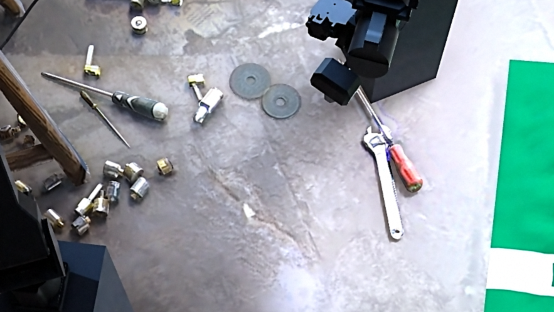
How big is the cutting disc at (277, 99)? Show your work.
Real size ≈ 7.2 cm
Edges: (267, 91), (295, 115)
Apparent size = √((295 − 267)² + (115 − 91)²) = 37 px
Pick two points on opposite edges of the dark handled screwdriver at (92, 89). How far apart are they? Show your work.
Real size ≈ 26.0 cm
Edges: (41, 72), (167, 114)
Apparent size = √((167 − 41)² + (114 − 72)²) = 133 px
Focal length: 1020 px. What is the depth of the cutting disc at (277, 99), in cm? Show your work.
Depth = focal length × real size / apparent size = 1020 × 7.2 / 37 = 198.5 cm
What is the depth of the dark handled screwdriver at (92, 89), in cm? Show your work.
Depth = focal length × real size / apparent size = 1020 × 26.0 / 133 = 199.4 cm
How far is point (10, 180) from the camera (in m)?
1.168
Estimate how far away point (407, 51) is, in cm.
181.1
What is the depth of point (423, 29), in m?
1.765
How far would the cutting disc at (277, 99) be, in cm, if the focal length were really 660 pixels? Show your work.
Depth = focal length × real size / apparent size = 660 × 7.2 / 37 = 128.4 cm
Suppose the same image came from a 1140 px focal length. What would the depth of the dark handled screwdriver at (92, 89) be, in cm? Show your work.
Depth = focal length × real size / apparent size = 1140 × 26.0 / 133 = 222.9 cm
